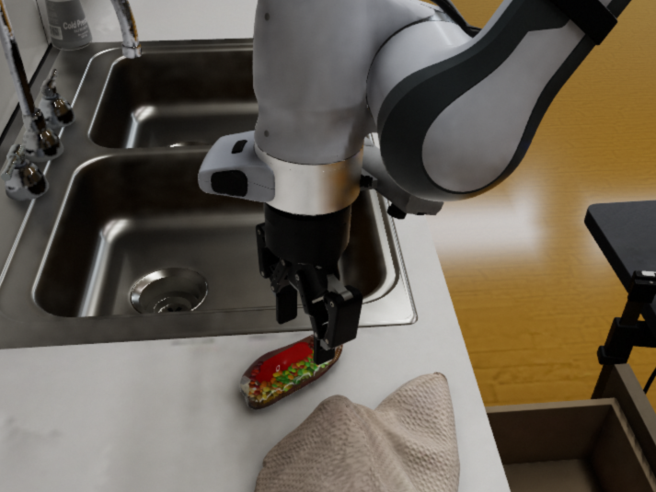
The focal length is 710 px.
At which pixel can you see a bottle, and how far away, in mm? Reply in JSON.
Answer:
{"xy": [68, 11], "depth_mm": 1350}

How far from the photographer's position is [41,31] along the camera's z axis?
1.365 metres

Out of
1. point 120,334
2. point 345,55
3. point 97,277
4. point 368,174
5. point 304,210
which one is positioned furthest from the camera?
point 97,277

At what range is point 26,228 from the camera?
95.0cm

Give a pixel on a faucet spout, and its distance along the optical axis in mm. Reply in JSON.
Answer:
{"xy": [121, 6], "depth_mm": 876}

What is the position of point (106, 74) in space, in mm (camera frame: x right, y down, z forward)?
(-401, -309, 1316)

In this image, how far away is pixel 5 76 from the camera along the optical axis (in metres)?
1.165

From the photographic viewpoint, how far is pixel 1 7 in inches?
37.46

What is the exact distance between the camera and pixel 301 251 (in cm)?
59.7

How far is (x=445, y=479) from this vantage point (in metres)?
0.611

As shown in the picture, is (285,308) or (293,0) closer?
(293,0)

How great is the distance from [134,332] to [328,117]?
39.3cm

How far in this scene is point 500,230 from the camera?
238.5cm

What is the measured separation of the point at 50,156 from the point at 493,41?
821mm

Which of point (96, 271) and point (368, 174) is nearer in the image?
point (368, 174)

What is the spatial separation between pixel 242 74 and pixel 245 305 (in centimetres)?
60.0

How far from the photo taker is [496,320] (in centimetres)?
204.4

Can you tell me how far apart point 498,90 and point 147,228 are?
0.816 m

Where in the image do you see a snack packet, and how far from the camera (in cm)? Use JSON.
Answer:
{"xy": [267, 384], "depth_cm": 71.7}

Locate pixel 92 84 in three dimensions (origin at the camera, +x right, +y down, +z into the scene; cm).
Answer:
(-41.7, -28.6, 128.7)
